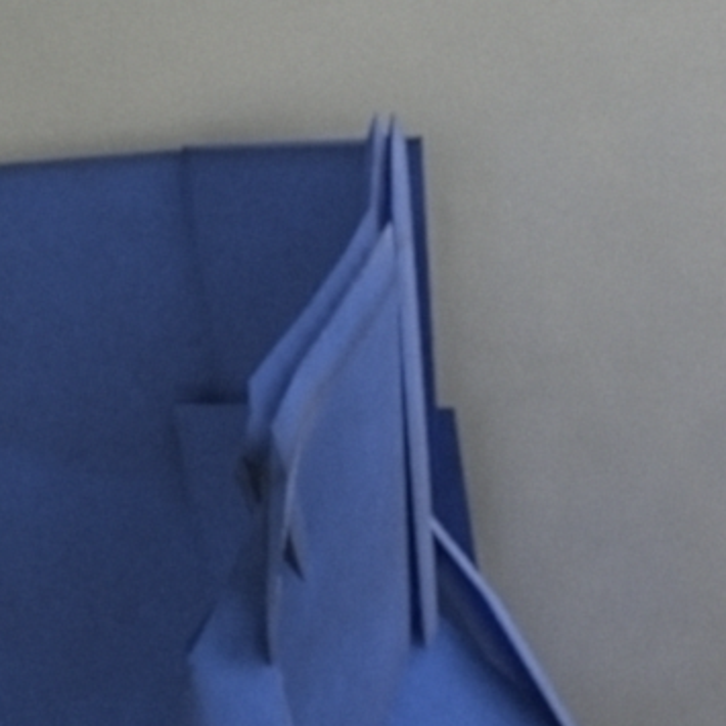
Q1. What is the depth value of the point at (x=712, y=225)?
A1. 28.9 cm

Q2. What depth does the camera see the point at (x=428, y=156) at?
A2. 30.9 cm

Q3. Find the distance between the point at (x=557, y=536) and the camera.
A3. 31.0 cm

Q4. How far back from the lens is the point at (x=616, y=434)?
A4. 30.2 cm

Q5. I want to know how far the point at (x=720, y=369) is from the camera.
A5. 29.2 cm

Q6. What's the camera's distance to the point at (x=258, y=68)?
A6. 32.1 cm

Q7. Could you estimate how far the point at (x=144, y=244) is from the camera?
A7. 33.2 cm

